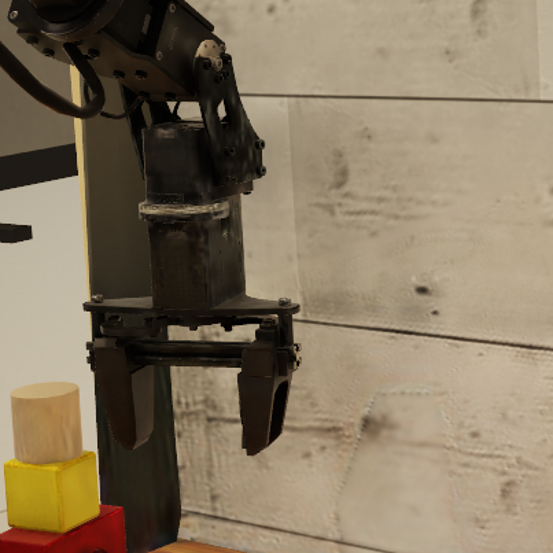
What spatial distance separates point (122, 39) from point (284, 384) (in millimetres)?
174

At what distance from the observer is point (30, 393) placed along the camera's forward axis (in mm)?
904

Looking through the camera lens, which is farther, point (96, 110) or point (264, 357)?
point (264, 357)

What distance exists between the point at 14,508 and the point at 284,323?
0.140 meters

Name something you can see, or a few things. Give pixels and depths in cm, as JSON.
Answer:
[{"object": "yellow cube block", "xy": [72, 487], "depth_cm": 90.3}, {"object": "natural wood cylinder", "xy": [45, 421], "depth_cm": 89.7}]

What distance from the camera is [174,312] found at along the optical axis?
3.079ft

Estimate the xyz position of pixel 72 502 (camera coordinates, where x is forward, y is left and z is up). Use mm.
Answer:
(904, 86, -95)

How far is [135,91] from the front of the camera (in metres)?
0.934

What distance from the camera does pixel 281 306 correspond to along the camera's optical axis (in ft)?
3.053

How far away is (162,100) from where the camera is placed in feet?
3.078

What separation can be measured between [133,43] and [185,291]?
0.378 ft

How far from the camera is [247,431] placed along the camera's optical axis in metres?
0.936

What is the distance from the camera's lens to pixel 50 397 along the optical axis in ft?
2.938

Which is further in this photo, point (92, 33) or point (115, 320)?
point (115, 320)

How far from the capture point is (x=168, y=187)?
36.66 inches

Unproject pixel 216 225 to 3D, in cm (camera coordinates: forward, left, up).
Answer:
(93.8, 2.6, 2.2)
